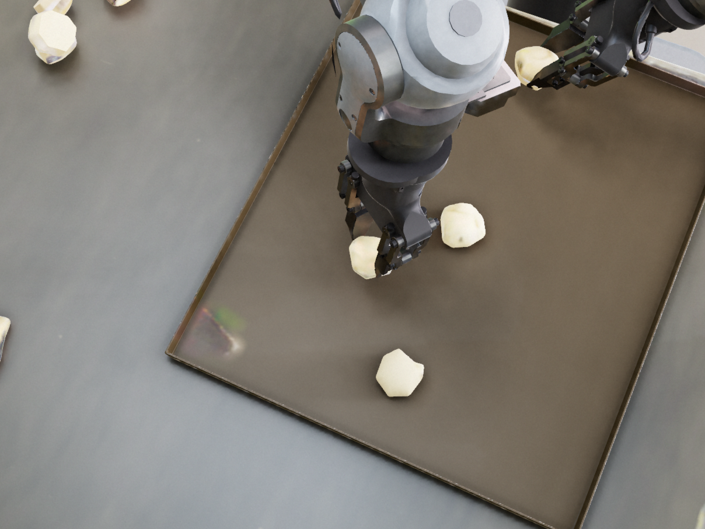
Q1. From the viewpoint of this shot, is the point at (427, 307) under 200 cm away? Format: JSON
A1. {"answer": true}

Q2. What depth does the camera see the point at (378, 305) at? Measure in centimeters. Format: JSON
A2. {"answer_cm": 103.7}

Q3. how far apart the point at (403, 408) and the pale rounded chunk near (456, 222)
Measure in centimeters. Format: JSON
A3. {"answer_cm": 17.5}

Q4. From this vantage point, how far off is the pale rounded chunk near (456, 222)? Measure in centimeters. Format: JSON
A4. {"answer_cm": 104.1}

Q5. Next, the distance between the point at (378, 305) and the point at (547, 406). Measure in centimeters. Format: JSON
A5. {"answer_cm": 17.4}

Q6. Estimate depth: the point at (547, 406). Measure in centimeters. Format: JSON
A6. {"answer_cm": 100.6}

